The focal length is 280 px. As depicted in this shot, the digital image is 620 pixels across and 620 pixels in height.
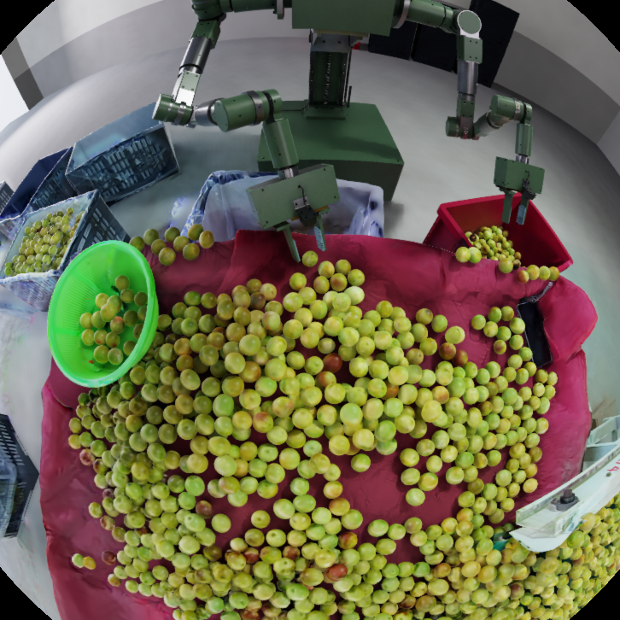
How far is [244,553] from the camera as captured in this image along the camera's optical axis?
333 mm

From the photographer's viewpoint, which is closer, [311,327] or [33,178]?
[311,327]

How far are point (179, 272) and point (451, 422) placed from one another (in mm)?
584

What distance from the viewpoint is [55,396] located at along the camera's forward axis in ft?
1.31

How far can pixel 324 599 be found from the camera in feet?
0.91

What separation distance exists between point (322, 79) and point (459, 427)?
3.978 ft

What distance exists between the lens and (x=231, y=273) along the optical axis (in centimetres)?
50.6

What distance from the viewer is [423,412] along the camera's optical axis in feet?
1.34

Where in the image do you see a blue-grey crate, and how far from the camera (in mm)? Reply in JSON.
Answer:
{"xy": [110, 172], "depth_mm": 924}

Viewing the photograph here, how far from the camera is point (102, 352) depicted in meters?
0.43

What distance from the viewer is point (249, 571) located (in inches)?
12.44

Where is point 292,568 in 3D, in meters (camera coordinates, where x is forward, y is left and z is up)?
(0.307, 0.028, -0.413)

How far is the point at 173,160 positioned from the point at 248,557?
1.46 metres

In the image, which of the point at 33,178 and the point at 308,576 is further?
the point at 33,178

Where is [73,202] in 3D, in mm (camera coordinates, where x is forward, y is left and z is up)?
(712, 876, 398)

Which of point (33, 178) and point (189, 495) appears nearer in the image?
point (189, 495)

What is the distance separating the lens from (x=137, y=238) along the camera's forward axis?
1.592ft

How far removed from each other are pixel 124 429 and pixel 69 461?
0.22m
